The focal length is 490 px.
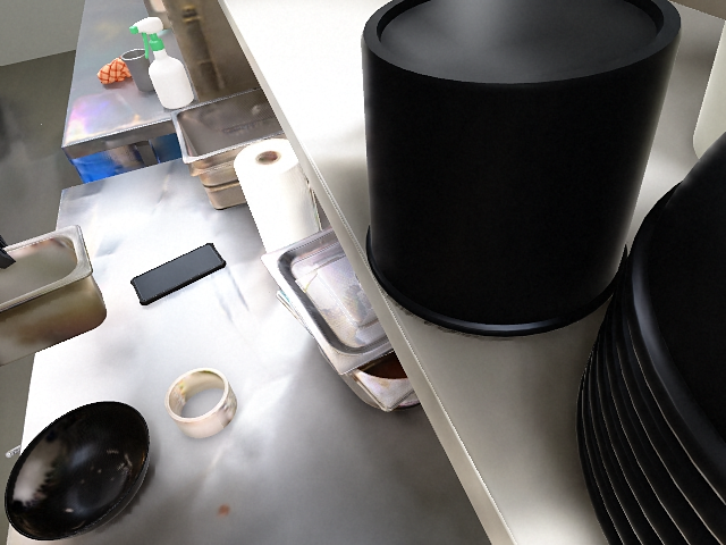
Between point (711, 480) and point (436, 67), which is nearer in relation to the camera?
point (711, 480)

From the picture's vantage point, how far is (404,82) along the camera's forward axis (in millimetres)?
129

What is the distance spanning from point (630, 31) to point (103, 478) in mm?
764

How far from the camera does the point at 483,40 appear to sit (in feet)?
0.47

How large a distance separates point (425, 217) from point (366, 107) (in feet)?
0.13

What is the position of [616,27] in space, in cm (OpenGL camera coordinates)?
(7.2, 6.9, -13.9)

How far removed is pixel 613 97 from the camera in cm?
11.9

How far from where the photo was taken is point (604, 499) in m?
0.12

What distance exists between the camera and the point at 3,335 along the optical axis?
54.5 centimetres

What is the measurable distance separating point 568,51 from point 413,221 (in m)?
0.06

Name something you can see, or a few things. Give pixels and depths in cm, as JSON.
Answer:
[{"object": "empty black bowl", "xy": [77, 461], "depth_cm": 68.0}, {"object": "metal container", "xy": [48, 302], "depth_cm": 54.6}, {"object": "black smartphone", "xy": [182, 267], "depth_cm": 95.1}, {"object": "spray bottle", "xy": [176, 85], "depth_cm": 130.5}, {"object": "tape roll", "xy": [214, 380], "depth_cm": 74.4}]

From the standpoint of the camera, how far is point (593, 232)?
14.8 cm

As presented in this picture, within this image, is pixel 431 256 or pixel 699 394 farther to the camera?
pixel 431 256

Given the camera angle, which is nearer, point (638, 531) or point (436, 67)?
point (638, 531)

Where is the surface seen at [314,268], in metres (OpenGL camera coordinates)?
(-0.076, 0.006, -0.776)

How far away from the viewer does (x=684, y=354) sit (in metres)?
0.09

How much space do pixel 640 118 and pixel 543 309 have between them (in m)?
0.07

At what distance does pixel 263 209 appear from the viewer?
0.86 metres
